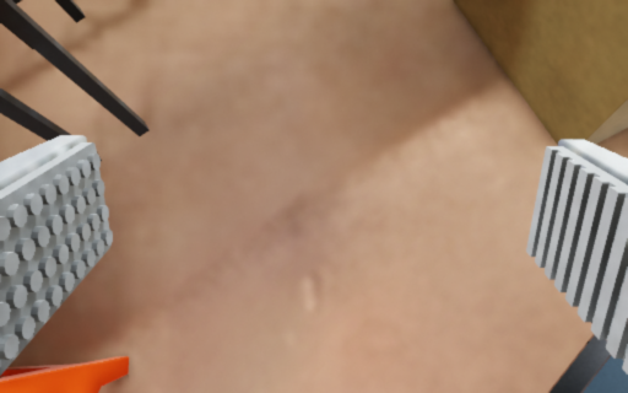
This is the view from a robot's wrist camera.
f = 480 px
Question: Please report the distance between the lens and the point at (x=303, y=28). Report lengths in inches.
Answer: Roughly 48.7in.

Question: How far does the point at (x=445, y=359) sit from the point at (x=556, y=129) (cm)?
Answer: Roughly 53.7cm.

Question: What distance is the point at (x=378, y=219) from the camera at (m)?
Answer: Roughly 1.070m.

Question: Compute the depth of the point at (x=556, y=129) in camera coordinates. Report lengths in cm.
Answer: Roughly 103.4cm.

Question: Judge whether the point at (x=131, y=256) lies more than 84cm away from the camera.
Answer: Yes.

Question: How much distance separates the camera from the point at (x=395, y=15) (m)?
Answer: Roughly 1.210m.

